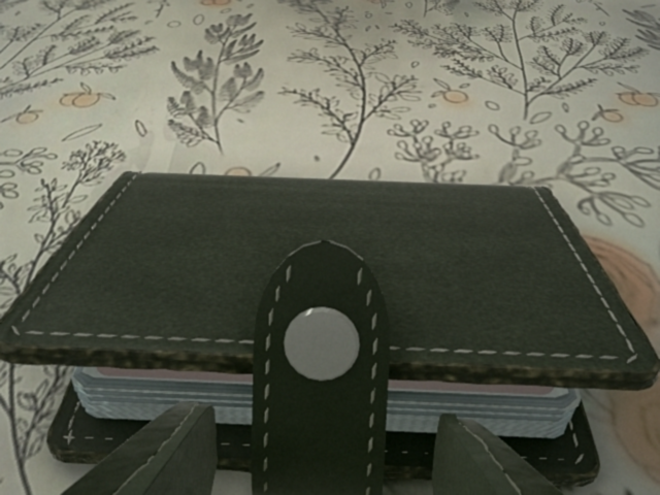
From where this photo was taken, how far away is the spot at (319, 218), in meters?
Depth: 0.130 m.
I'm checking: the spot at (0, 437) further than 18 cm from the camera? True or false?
False.
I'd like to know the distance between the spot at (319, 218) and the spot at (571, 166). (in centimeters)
Best guess: 10.1 cm.
